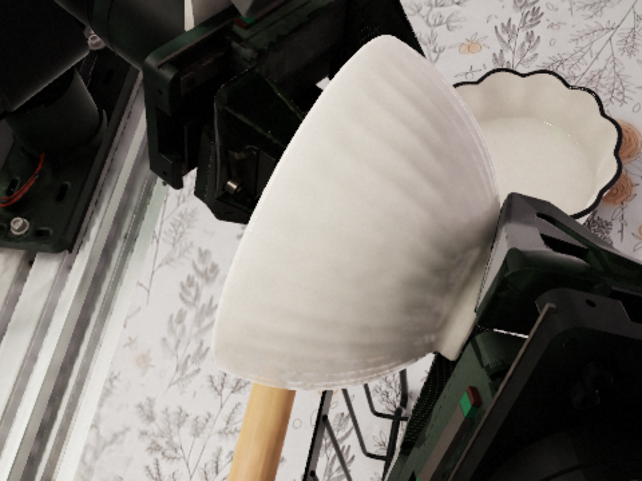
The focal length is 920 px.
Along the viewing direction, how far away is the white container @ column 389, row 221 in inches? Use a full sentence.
The depth of the white container @ column 389, row 221 is 9.5 inches.
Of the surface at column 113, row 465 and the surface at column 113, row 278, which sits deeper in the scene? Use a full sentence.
Comparing the surface at column 113, row 278 and the surface at column 113, row 465, the more distant object is the surface at column 113, row 278.
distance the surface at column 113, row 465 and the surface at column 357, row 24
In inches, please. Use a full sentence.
Between the surface at column 113, row 465 and the surface at column 357, row 24, the distance is 14.0 inches.
